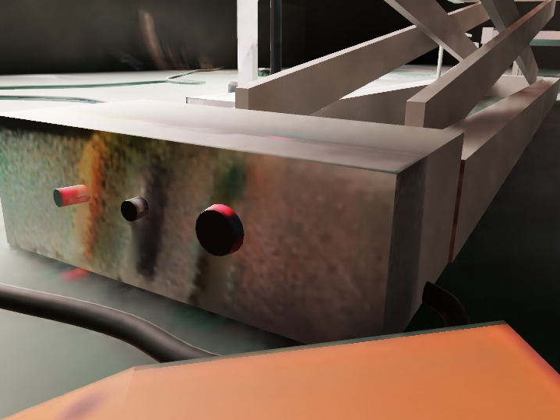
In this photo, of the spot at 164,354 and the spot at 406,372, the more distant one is the spot at 164,354.
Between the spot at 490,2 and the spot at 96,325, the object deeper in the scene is the spot at 490,2.
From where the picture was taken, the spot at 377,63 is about 103.9 cm away.
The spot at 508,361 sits 12.4 cm from the camera.
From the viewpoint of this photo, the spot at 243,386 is 12.2 cm away.
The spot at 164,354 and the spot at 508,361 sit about 24.3 cm from each other.
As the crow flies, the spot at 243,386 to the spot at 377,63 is 100.8 cm.
